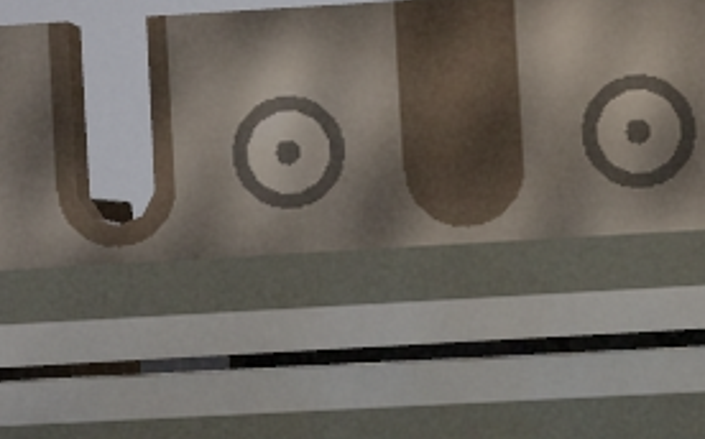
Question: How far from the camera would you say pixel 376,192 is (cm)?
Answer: roughly 15.2cm

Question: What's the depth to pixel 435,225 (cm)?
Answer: roughly 15.1cm

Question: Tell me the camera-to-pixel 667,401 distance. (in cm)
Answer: roughly 15.0cm

